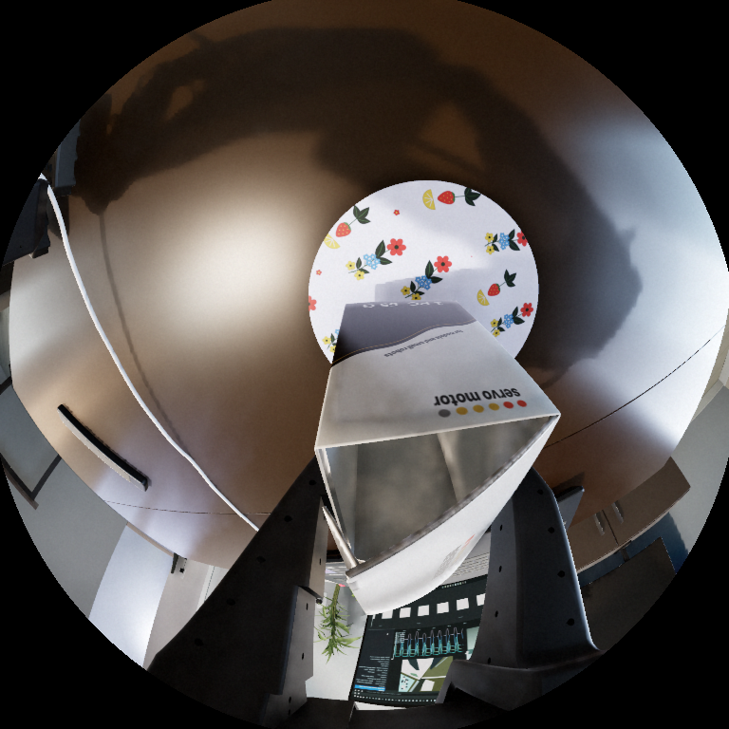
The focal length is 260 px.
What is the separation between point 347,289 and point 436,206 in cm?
4.6

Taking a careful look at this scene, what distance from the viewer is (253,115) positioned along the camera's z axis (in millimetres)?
62

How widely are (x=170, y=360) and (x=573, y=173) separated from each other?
0.23 metres

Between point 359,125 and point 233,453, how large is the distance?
202 mm

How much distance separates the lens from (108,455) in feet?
0.61

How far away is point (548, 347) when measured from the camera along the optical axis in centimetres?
11.2

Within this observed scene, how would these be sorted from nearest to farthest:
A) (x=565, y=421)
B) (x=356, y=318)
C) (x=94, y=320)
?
1. (x=356, y=318)
2. (x=94, y=320)
3. (x=565, y=421)

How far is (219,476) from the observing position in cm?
18.3

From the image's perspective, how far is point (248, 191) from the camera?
0.08 metres

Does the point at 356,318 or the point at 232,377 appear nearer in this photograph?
the point at 356,318

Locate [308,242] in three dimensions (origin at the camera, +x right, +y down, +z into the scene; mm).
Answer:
(-22, -48, 92)

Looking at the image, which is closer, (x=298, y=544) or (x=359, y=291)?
(x=298, y=544)

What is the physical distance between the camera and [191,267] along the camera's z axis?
9.6 cm

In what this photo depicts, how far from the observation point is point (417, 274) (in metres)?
0.09

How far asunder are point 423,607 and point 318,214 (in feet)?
1.80

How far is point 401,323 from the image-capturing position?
0.206 ft

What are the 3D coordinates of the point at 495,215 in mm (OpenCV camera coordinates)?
(50, -56, 78)

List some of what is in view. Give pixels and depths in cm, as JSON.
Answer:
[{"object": "tall plant", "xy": [332, 611], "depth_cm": 94.5}, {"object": "servo box", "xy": [392, 396], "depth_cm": 3.8}, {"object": "remote control", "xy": [128, 473], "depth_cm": 19.4}, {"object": "white cable", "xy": [136, 395], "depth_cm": 12.5}]
